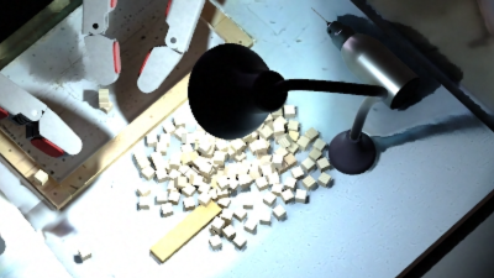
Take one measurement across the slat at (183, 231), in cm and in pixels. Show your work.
Actual size ≈ 8.1 cm
Edge pixels: (155, 256), (215, 204)
Apparent size = √((215 - 155)² + (256 - 204)²) = 79 px
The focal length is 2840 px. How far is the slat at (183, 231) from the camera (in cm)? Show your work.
Depth = focal length · actual size / apparent size = 2840 · 8.1 / 79 = 291.2 cm
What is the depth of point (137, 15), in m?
2.893
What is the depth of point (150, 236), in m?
2.785
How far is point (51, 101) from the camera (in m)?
2.851
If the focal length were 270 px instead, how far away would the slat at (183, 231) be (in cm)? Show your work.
Depth = focal length · actual size / apparent size = 270 · 8.1 / 79 = 27.7 cm
